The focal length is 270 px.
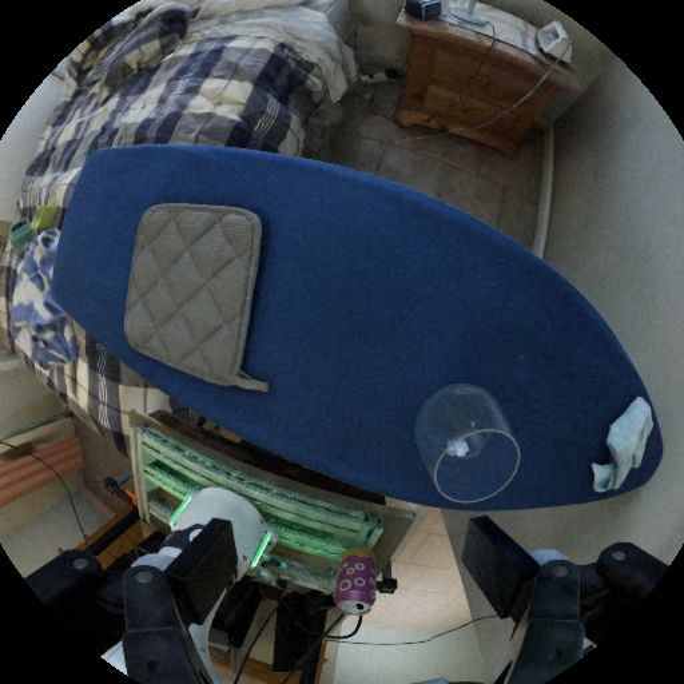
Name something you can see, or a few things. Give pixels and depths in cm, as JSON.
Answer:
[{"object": "clear glass cup", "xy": [462, 413], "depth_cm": 19.3}, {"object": "cloth", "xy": [632, 448], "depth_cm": 19.5}, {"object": "quilted pot holder", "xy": [210, 297], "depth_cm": 28.4}, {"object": "drawer", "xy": [492, 80], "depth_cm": 55.9}, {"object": "purple soda can", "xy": [348, 587], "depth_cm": 28.5}]

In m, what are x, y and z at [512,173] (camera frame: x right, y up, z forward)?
(0.870, 0.863, 1.019)

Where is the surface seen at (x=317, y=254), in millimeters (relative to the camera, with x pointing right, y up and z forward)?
(-26, 90, 272)

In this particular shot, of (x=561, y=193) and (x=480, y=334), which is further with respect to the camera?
(x=561, y=193)

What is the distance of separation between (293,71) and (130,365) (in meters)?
0.874

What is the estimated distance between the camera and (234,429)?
1.038 feet

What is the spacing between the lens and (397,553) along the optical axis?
129.2 cm

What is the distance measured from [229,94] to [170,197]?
479mm

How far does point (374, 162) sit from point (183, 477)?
4.518 ft

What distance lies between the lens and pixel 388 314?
0.891 feet

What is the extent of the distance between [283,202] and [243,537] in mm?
460

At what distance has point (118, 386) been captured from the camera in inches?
20.77

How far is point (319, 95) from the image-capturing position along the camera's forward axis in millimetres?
664

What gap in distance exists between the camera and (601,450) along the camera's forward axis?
0.254 meters

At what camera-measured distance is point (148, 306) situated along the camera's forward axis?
0.299m

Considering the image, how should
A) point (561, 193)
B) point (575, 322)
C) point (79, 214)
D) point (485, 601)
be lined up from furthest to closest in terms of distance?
point (561, 193), point (485, 601), point (79, 214), point (575, 322)

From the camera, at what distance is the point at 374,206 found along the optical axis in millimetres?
259

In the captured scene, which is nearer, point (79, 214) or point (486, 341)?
point (486, 341)
